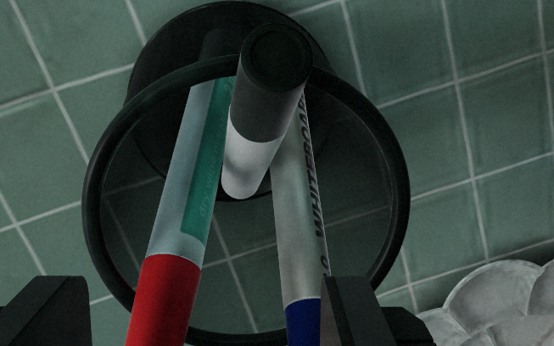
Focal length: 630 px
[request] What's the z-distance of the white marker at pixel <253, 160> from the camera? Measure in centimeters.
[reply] Maybe 18.0 cm.
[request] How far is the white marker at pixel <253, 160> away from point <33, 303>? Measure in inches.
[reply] Somewhere around 3.9 in.
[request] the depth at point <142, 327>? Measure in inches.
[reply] It's about 6.4 in away.
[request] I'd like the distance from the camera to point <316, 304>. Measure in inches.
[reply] 6.9 in from the camera.
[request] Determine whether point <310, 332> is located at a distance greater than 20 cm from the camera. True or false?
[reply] False
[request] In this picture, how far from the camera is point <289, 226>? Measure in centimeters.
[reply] Approximately 19.1 cm.
